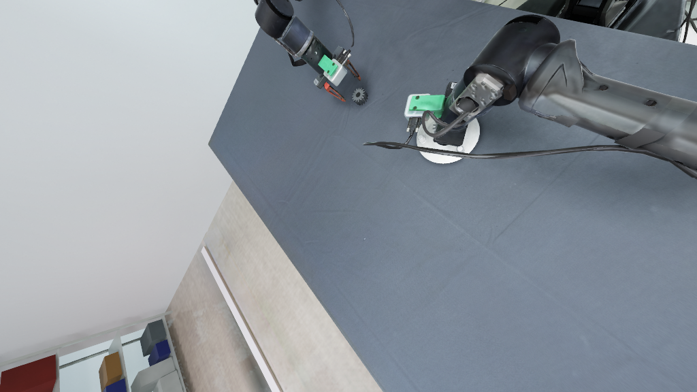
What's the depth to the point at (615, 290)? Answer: 352 millimetres
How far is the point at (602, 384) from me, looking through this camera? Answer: 350 millimetres
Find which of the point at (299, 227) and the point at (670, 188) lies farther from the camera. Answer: the point at (299, 227)
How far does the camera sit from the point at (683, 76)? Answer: 334 millimetres
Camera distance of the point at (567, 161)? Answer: 395 millimetres
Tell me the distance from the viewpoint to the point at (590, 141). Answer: 382 millimetres
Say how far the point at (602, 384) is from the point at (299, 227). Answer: 732 millimetres
